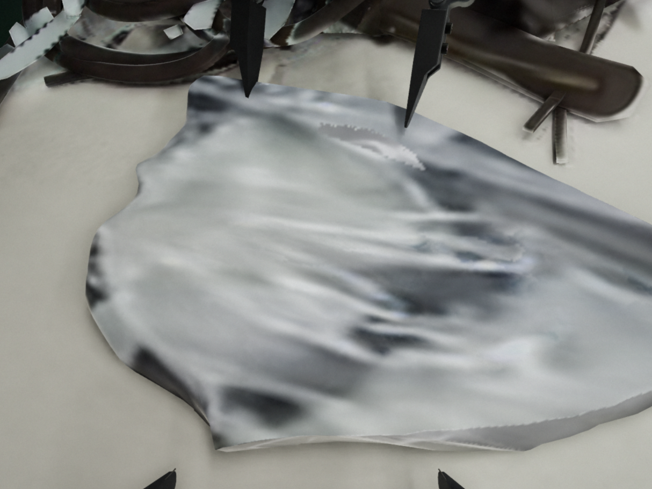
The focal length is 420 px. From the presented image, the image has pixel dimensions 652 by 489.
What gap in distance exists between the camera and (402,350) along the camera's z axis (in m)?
0.20

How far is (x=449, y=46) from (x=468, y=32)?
1.6cm

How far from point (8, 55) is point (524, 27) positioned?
383 mm

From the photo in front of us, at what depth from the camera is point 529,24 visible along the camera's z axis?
31.4 centimetres

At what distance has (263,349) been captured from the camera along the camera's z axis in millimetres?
198

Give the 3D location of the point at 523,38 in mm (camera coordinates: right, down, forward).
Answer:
(147, -152, 309)

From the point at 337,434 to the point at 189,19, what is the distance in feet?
0.93

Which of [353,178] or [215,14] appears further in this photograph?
[215,14]

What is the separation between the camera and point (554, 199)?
22.1 centimetres

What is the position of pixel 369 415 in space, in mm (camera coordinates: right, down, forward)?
(18, 72, 179)

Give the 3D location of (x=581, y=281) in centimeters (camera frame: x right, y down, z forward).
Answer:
(13.3, 1.9, 21.8)

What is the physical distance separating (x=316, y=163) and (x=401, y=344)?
0.12m

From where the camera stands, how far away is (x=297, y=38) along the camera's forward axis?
0.994 ft

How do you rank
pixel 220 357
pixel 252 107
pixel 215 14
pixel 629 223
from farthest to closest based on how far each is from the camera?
pixel 215 14
pixel 252 107
pixel 629 223
pixel 220 357

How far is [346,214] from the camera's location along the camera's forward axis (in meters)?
0.25

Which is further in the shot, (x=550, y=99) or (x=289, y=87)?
(x=550, y=99)

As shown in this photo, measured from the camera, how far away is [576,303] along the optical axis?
0.703 ft

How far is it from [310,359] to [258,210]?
0.09 metres

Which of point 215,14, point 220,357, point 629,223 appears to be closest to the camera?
point 220,357

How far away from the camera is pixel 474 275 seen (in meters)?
0.22

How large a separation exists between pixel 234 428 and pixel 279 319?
0.05 metres

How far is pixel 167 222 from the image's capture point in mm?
225

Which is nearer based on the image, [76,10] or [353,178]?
[353,178]
